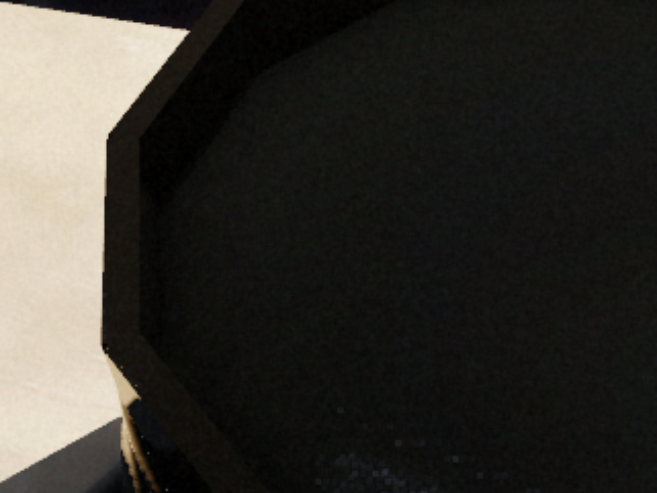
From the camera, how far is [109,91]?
1.284ft

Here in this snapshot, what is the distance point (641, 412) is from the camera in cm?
6.5

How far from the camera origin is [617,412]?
0.214ft

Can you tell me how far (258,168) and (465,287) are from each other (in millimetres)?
17

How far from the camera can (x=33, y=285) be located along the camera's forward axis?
1.110ft

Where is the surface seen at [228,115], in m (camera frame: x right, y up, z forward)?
(-0.007, 0.009, 0.083)

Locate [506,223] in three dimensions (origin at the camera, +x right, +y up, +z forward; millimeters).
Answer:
(11, 1, 75)

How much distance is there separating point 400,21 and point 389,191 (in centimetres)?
1.7

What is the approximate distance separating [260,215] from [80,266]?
27.2 centimetres

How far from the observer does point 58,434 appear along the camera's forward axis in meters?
0.305

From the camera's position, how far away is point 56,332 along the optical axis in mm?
327

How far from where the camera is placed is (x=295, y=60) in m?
0.087

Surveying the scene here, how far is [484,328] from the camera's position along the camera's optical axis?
7.0 cm

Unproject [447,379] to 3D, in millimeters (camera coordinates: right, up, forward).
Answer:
(7, -7, 68)

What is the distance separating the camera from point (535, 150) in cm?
7.9

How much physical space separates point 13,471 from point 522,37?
0.792ft
